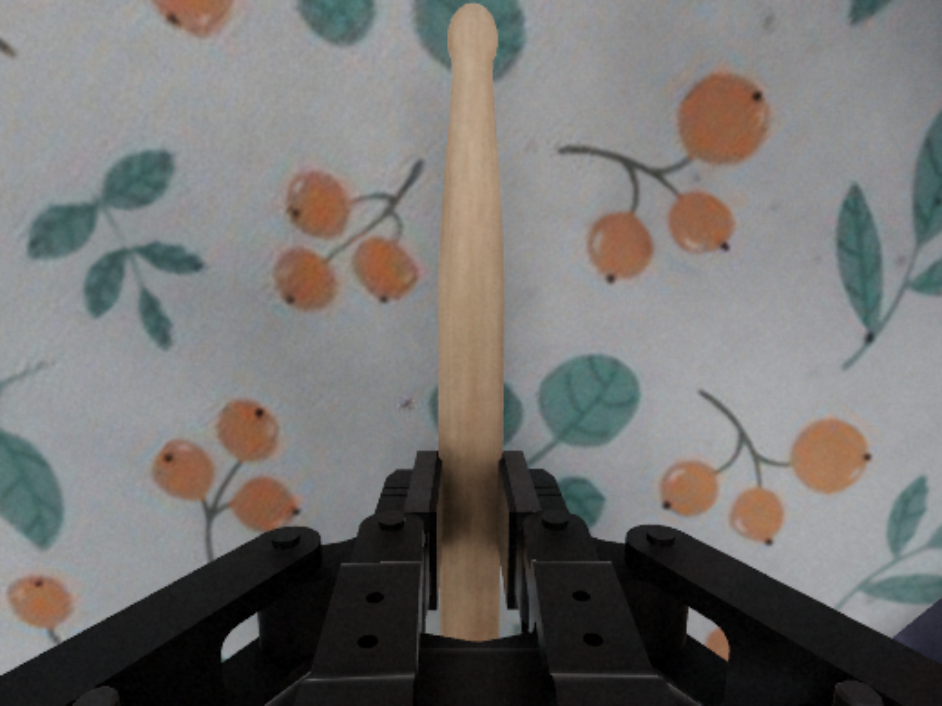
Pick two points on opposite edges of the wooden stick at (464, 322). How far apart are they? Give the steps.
Actual size ≈ 1.6 cm
Endpoints: (438, 322), (505, 322)
Size in the image = 505 - 438 = 67 px
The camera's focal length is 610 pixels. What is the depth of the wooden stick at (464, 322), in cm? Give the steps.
Distance from the camera = focal length × actual size / size in the image = 610 × 1.6 / 67 = 14.6 cm
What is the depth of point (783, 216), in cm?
19.6
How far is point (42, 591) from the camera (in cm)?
22.2
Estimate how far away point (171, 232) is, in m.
0.193
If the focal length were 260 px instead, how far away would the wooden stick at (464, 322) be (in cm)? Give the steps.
Distance from the camera = focal length × actual size / size in the image = 260 × 1.6 / 67 = 6.2 cm
